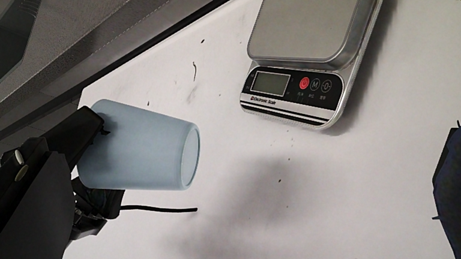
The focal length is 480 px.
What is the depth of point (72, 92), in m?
1.176
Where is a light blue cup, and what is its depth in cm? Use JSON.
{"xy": [166, 144], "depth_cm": 35.9}
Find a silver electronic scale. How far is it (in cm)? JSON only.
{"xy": [298, 35], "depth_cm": 44.3}
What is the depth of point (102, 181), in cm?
37.4
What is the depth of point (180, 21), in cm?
77.3
